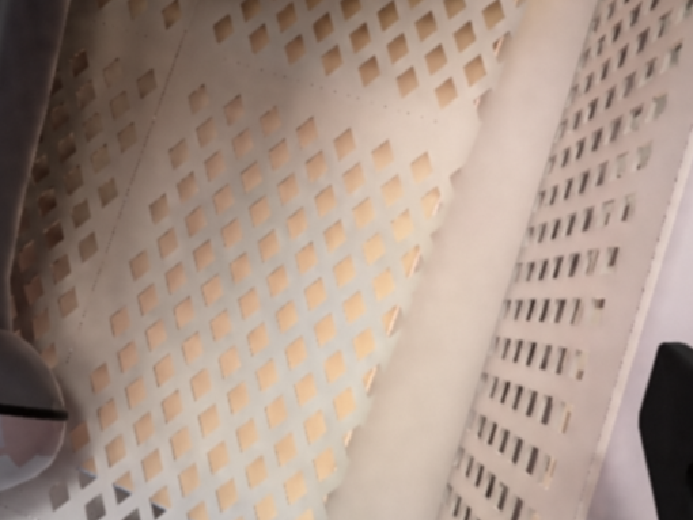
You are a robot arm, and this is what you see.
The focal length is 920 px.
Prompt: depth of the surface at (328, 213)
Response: About 28.6 cm from the camera.

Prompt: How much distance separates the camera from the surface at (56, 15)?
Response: Its depth is about 27.4 cm.

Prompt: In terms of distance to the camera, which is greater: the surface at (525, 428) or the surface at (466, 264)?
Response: Looks like the surface at (466, 264).

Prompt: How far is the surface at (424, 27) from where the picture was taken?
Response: The depth is 29.2 cm.

